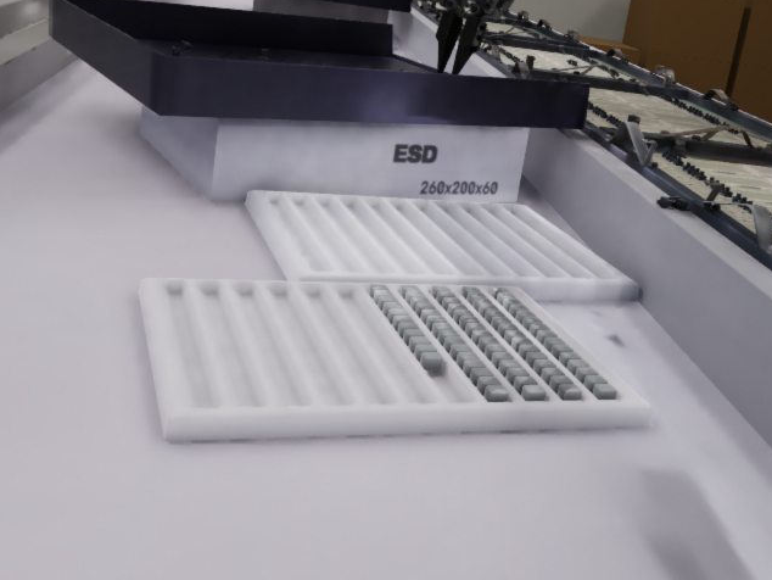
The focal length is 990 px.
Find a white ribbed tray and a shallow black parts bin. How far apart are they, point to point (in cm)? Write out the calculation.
White ribbed tray: at (460, 367), depth ~ 46.2 cm
Shallow black parts bin: at (314, 83), depth ~ 68.1 cm
Difference in the image plane ~ 18.0 cm
Depth difference = 68.1 - 46.2 = 21.9 cm
Straight-line distance = sqrt(difference in the image plane**2 + depth difference**2) = sqrt(18.0**2 + 21.9**2) = 28.3 cm
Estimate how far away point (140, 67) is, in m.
0.658
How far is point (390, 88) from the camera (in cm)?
71.4
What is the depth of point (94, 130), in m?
0.836
